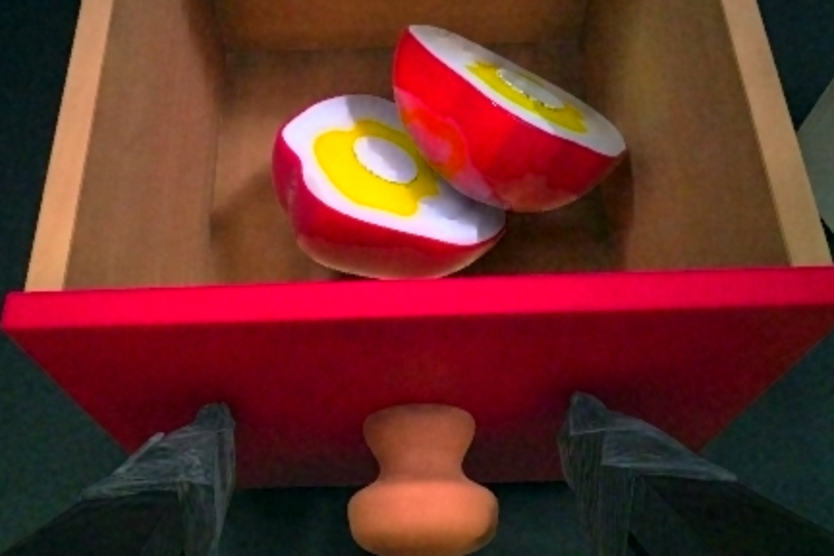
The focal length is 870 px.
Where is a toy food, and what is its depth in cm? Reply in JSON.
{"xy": [454, 93], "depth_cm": 17.3}
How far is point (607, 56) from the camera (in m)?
0.21
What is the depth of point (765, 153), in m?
0.12
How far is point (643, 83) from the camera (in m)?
0.18
